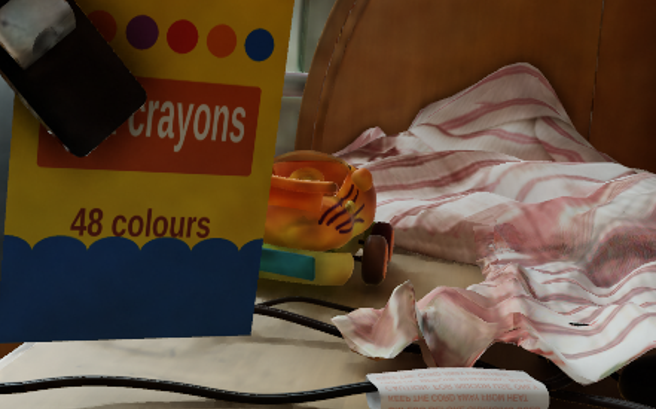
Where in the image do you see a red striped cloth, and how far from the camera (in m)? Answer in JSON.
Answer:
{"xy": [583, 208], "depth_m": 0.625}

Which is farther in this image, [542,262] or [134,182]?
[542,262]

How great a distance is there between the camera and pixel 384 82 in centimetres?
100.0

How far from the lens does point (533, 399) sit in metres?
0.368

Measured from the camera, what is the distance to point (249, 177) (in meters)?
0.251

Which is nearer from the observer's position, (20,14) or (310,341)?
(20,14)

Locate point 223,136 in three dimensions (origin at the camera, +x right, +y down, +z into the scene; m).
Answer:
(-0.025, -0.017, 0.245)

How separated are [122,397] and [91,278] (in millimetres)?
148

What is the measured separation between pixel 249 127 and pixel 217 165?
1.2 centimetres

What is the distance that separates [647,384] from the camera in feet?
1.299

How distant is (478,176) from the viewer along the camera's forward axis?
71.3 centimetres

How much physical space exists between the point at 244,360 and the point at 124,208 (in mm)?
200

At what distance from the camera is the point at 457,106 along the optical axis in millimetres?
945

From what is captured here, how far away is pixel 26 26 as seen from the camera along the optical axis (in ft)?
0.643

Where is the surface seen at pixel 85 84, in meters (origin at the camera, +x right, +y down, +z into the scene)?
(-0.052, -0.026, 0.216)

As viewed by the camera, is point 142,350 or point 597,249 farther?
point 597,249

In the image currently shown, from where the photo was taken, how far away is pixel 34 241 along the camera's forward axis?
227 millimetres

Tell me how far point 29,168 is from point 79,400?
0.544 feet
